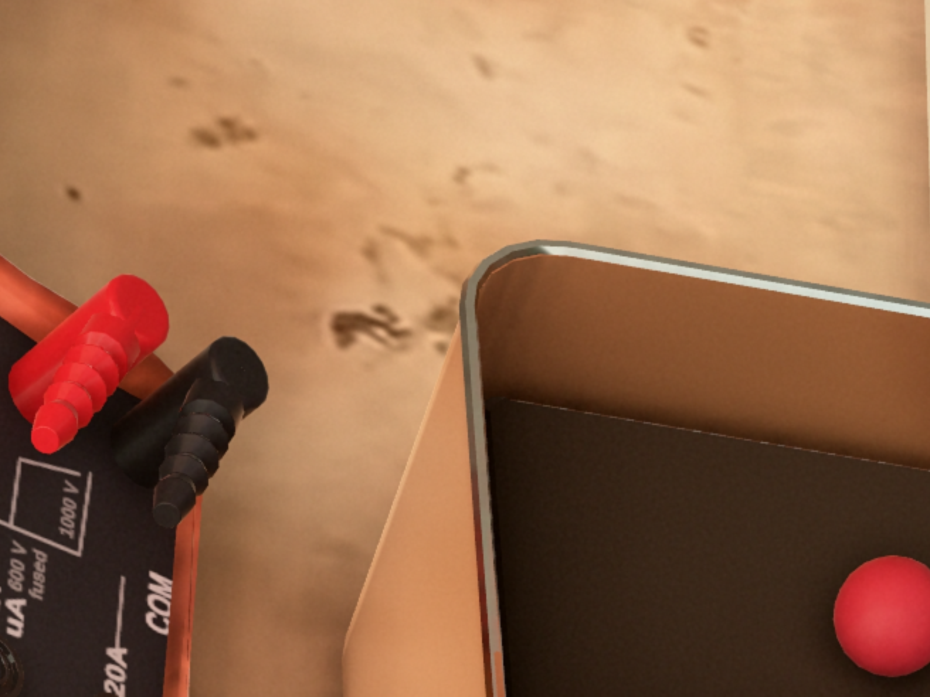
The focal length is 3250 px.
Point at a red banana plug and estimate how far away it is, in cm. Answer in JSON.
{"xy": [40, 386], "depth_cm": 42.8}
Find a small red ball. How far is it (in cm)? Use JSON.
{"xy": [888, 598], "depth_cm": 42.0}
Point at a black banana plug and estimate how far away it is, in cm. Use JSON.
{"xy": [146, 451], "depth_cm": 43.9}
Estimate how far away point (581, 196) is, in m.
0.560
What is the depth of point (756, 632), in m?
0.429
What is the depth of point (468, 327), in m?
0.422
